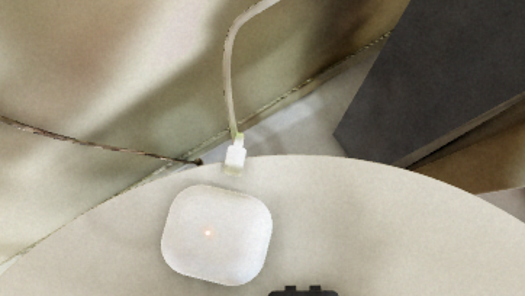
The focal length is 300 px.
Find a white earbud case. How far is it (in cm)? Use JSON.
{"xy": [240, 243], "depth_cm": 14.4}
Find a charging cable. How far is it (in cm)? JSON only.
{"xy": [237, 155], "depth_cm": 16.4}
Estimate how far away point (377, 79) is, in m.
0.445
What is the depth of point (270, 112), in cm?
75.3
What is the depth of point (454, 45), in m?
0.296
